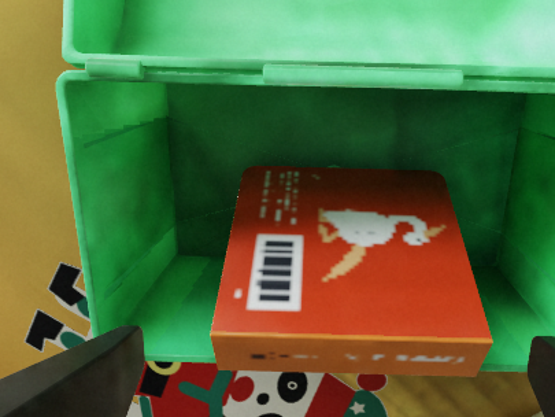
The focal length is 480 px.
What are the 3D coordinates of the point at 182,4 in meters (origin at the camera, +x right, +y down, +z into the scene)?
(-0.026, -0.056, 0.135)

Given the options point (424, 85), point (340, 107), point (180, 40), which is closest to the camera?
point (424, 85)

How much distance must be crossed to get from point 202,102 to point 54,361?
10.3cm

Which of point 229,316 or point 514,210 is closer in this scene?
point 229,316

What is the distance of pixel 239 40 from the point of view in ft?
0.426

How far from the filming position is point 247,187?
0.158 meters

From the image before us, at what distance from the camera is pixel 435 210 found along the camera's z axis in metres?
0.148

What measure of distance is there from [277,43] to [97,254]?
7.4cm

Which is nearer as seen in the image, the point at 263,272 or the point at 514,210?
the point at 263,272

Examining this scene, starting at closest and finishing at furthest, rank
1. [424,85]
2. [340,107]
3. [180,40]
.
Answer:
[424,85] < [180,40] < [340,107]

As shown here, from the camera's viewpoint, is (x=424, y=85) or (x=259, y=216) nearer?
(x=424, y=85)

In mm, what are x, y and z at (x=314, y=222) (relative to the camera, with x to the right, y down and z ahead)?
(11, 4, 145)

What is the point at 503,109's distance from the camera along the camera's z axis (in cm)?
15.9

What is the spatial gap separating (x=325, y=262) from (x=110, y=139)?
2.67 inches

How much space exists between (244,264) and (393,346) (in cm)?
4.6

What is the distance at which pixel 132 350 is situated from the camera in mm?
101

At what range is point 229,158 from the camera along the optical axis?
0.565ft

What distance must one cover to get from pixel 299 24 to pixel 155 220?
8.0cm

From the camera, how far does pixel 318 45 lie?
128 mm

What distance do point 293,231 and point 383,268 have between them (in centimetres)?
2.9

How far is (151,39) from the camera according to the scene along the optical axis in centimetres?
13.1

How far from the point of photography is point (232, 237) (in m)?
0.142

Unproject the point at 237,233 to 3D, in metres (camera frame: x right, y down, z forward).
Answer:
(-0.012, 0.008, 0.143)
